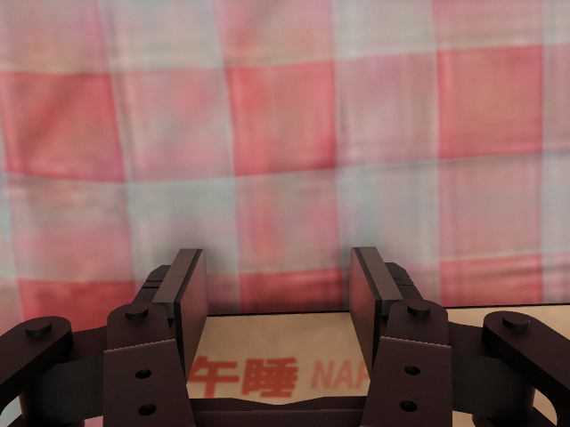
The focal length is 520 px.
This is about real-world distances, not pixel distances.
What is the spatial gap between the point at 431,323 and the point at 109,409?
0.210 feet

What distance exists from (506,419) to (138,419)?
7.5cm

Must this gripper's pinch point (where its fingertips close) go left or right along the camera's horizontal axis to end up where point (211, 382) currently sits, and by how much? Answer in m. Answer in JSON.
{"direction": "left", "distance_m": 0.021}

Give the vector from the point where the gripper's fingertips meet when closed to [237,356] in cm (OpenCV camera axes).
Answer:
(-1.3, 2.3, 0.8)

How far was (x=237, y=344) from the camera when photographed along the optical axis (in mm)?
159

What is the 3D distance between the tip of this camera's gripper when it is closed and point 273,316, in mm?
12

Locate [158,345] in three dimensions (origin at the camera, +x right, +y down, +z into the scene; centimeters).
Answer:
(-2.2, 2.3, 9.0)

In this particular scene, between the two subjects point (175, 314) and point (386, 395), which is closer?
point (386, 395)

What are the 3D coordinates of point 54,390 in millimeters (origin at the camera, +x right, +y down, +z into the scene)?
(-46, 35, 104)

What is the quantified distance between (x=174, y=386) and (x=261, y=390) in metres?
0.088

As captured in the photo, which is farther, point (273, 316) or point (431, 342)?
point (273, 316)

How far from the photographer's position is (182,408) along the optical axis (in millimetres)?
74

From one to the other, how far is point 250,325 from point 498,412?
0.075m

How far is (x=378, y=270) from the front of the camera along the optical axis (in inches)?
5.29

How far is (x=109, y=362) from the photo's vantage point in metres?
0.085

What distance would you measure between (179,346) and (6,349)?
0.037 metres

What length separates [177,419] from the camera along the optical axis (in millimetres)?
72

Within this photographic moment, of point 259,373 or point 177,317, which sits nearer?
point 177,317

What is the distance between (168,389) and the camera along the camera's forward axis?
0.257ft

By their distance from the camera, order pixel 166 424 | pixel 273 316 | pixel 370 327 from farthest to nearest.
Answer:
pixel 273 316
pixel 370 327
pixel 166 424

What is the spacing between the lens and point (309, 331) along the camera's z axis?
0.523ft

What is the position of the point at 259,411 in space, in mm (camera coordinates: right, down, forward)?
(-4, 32, 83)

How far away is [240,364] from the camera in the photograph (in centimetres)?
16.0

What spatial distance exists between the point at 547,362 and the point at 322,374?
0.080 meters

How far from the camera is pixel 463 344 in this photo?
108 millimetres

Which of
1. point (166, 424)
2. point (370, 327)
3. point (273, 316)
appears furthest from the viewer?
point (273, 316)
